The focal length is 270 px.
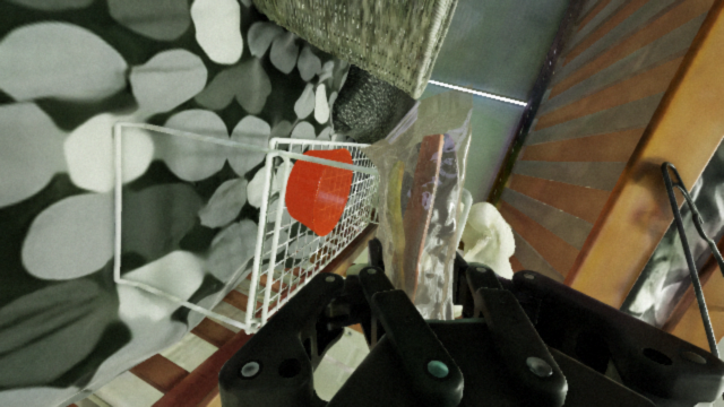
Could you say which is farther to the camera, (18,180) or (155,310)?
(155,310)

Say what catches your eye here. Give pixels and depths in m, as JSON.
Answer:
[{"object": "white wire shelf rack", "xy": [264, 317], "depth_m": 0.325}, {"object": "black clothes hanger", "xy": [672, 174], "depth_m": 0.435}]

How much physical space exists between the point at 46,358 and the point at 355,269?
1.223ft

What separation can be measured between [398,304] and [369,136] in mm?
774

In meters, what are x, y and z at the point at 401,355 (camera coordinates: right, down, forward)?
(0.010, 0.041, 0.071)

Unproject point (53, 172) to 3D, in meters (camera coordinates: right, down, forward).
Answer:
(-0.279, -0.028, 0.243)

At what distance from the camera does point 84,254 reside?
288 mm

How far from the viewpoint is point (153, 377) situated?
0.40 metres

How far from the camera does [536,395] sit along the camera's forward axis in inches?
2.41

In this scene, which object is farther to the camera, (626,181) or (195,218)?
(626,181)

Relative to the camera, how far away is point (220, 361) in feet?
1.45

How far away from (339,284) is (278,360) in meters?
0.04

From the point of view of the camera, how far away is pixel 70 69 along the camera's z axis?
0.23 metres

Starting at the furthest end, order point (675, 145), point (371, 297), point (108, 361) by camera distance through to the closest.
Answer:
point (675, 145), point (108, 361), point (371, 297)

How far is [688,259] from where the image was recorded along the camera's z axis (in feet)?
1.28

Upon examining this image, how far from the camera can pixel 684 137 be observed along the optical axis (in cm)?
43.8

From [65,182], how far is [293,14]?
12.38 inches

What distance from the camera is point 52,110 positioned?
0.23 metres
